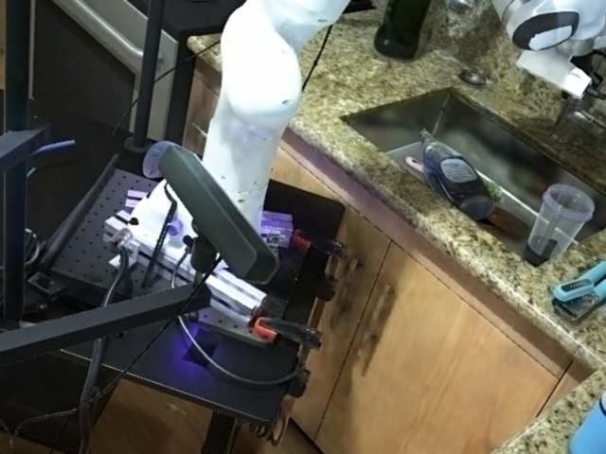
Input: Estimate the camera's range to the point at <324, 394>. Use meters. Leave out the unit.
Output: 1.87
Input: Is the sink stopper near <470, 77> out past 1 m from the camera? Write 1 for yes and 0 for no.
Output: 1
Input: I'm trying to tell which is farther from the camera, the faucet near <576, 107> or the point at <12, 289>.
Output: faucet near <576, 107>
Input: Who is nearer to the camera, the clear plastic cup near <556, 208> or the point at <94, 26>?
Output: clear plastic cup near <556, 208>
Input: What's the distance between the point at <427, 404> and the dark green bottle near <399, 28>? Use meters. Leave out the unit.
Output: 0.87
